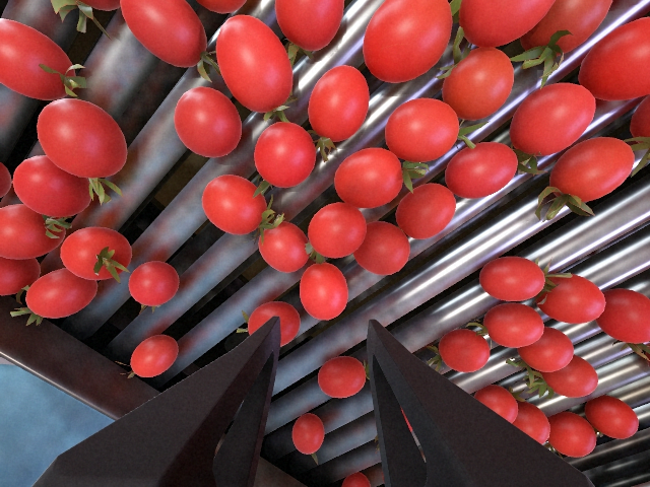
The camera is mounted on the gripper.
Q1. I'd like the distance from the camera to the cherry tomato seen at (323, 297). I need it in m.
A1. 0.128 meters

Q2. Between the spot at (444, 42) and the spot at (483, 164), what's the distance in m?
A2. 0.048 meters

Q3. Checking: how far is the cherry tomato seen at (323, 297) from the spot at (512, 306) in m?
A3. 0.114 meters

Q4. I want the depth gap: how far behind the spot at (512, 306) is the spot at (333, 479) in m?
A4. 0.090 meters

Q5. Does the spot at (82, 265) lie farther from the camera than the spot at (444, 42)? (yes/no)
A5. yes

